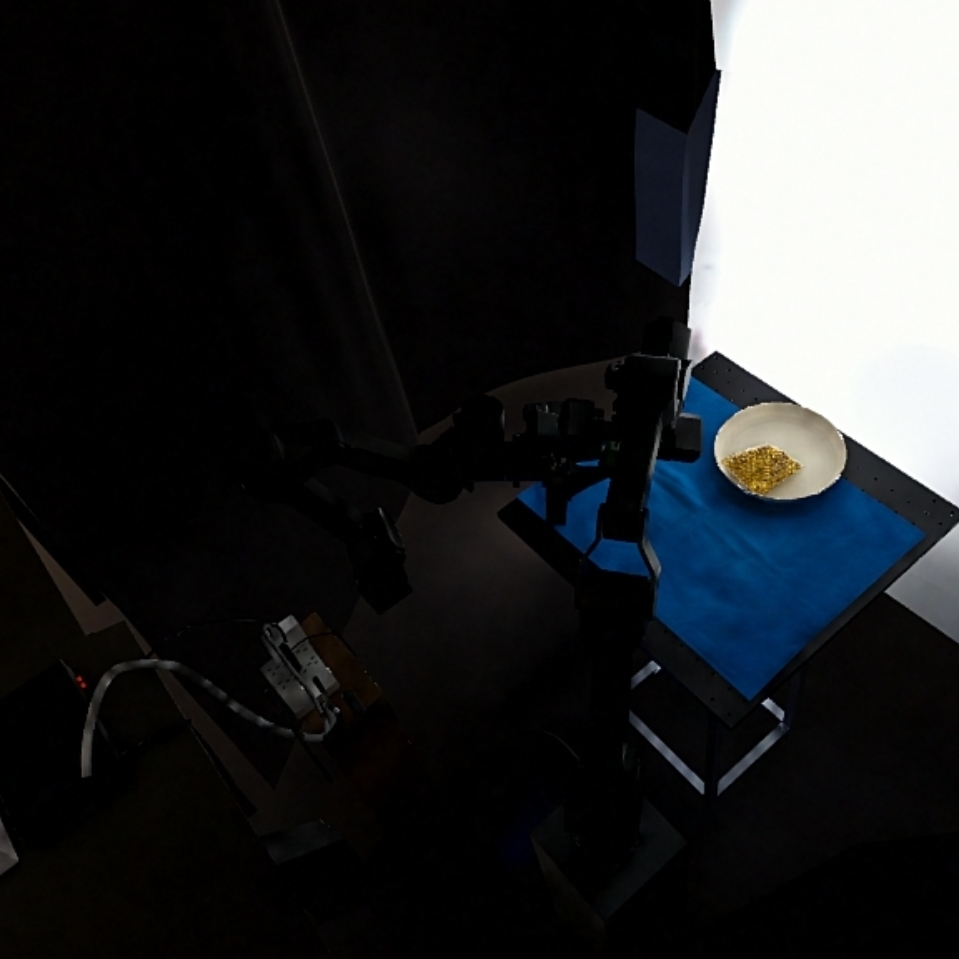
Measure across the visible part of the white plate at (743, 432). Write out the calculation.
Physical span ≈ 19.8 cm
Edges: (714, 452), (845, 452)
Span in the image = 845 − 714 = 131 px
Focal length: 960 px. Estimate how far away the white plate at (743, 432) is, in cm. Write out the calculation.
Depth = focal length × physical span ÷ span in the image = 960 × 19.8 ÷ 131 = 145.1 cm
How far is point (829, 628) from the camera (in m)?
1.330
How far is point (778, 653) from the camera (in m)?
1.314
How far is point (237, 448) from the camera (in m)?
1.190
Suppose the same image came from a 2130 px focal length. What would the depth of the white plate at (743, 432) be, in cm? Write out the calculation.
Depth = focal length × physical span ÷ span in the image = 2130 × 19.8 ÷ 131 = 321.9 cm
